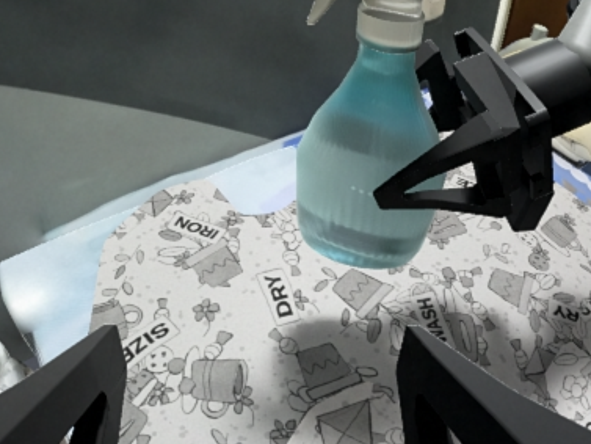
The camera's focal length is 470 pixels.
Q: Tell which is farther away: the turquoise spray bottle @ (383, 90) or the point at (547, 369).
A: the point at (547, 369)
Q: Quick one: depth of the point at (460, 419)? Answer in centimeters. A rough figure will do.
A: 7 centimeters
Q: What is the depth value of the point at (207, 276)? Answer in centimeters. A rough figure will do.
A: 44 centimeters
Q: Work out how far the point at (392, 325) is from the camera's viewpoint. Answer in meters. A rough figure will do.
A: 0.41 meters
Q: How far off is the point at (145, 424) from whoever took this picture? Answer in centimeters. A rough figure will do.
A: 33 centimeters
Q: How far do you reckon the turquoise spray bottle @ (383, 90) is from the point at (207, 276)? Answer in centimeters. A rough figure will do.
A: 27 centimeters
